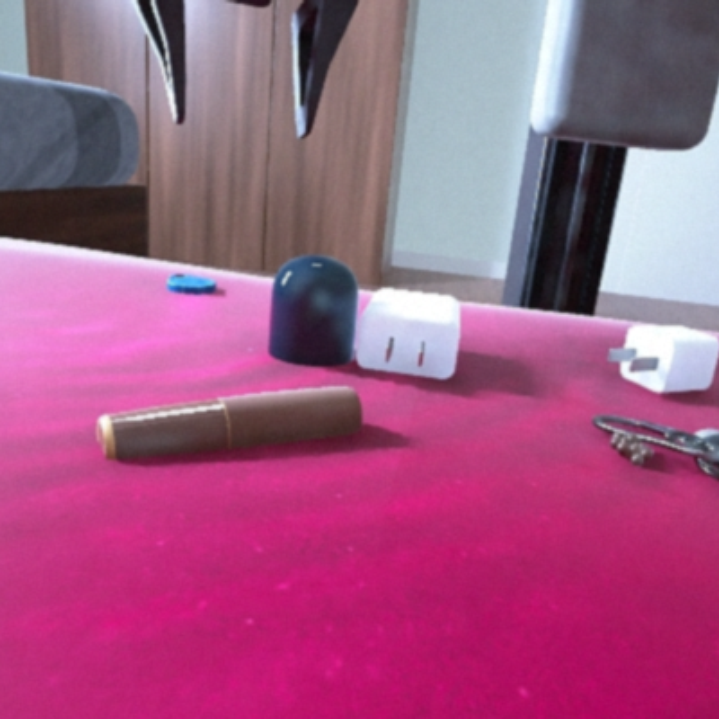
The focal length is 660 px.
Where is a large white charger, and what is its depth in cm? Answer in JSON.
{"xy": [401, 347], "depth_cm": 26.5}
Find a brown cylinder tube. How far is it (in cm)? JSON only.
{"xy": [272, 414], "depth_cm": 18.3}
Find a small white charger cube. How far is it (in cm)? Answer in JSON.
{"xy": [653, 365], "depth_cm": 28.1}
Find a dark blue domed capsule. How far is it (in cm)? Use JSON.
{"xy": [299, 297], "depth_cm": 25.6}
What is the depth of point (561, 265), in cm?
81.0
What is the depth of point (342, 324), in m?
0.263
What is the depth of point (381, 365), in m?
0.268
